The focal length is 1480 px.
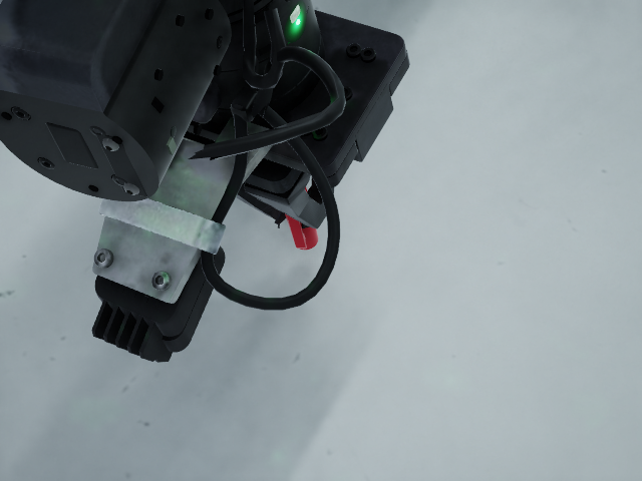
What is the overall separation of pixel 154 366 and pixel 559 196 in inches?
7.67

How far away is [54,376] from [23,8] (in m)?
0.267

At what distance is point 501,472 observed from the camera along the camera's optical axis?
0.597 m

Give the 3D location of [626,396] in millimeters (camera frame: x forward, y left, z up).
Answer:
(607, -125, -64)

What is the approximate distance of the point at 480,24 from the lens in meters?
0.722

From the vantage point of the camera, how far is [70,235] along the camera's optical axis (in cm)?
69.3

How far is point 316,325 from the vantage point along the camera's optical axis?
647 mm

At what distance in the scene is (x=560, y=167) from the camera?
2.201 ft

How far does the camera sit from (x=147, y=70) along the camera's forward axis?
1.420 feet

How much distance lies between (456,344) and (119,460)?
0.497 ft

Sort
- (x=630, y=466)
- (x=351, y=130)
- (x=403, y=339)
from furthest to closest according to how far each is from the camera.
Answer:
(x=403, y=339)
(x=630, y=466)
(x=351, y=130)

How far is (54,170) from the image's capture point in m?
0.463

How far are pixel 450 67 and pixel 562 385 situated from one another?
0.581 ft

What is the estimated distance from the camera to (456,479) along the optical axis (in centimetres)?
59.9

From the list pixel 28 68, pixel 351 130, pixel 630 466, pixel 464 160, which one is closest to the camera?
pixel 28 68

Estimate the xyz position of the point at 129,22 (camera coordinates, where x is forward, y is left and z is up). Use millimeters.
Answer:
(424, 55, 62)

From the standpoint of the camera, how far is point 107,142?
0.431 meters

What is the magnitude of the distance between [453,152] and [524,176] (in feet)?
0.116

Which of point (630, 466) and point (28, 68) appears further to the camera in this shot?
point (630, 466)

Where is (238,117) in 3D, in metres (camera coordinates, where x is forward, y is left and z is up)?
(0.513, 0.029, 0.043)

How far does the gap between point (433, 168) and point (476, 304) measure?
0.075m

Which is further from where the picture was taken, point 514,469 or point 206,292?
point 514,469

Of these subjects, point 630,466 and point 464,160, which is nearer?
point 630,466
